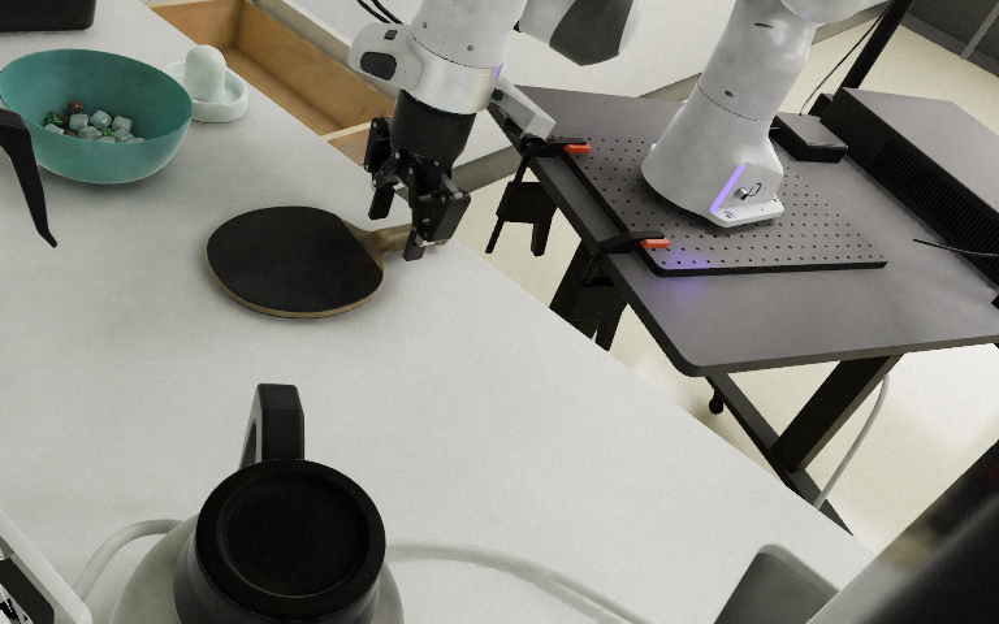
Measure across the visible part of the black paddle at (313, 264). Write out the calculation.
Actual size ~ 16.5 cm
Opposite edges: (205, 248), (383, 275)
Size in the image = sqrt((383 - 205)**2 + (275 - 248)**2) = 180 px
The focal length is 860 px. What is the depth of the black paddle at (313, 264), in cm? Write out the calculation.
Depth = focal length * actual size / size in the image = 860 * 16.5 / 180 = 78.8 cm
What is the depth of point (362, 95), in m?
1.32
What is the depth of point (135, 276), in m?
0.75
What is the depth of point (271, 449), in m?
0.46
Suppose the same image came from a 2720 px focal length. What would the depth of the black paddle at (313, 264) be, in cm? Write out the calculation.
Depth = focal length * actual size / size in the image = 2720 * 16.5 / 180 = 249.3 cm
